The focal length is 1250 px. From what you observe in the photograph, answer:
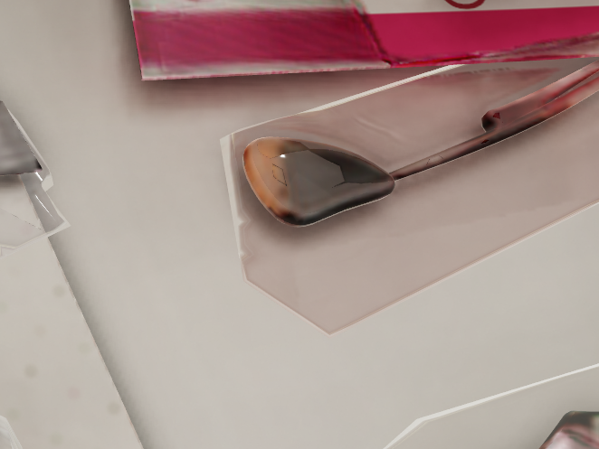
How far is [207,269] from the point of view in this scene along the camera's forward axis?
0.265m

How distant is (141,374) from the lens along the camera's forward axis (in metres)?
0.252

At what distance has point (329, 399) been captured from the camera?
26.2 centimetres

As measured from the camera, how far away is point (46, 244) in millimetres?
244

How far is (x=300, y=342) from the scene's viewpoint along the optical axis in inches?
10.43

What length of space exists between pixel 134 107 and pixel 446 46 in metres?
0.073

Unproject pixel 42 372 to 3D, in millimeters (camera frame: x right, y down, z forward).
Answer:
(-48, 28, 234)

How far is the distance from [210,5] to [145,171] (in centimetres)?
3.9

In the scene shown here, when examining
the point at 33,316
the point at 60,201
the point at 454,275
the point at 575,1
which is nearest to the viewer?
the point at 33,316

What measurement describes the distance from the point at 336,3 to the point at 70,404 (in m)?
0.111

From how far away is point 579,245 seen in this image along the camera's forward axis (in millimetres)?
296

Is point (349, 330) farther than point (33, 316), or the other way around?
point (349, 330)

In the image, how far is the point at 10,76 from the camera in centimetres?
26.7

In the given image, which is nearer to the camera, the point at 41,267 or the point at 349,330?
the point at 41,267

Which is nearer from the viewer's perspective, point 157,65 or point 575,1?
point 157,65

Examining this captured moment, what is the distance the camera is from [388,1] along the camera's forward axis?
0.290 meters

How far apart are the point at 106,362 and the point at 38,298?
21 millimetres

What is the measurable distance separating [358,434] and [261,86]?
0.082 meters

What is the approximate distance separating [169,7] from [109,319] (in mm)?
69

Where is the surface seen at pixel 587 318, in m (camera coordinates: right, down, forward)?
(0.067, 0.022, 0.289)

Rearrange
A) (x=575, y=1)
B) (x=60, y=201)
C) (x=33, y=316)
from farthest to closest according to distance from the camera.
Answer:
(x=575, y=1)
(x=60, y=201)
(x=33, y=316)

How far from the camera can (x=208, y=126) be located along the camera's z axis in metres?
0.277

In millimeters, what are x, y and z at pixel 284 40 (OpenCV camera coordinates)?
(-3, -41, 276)
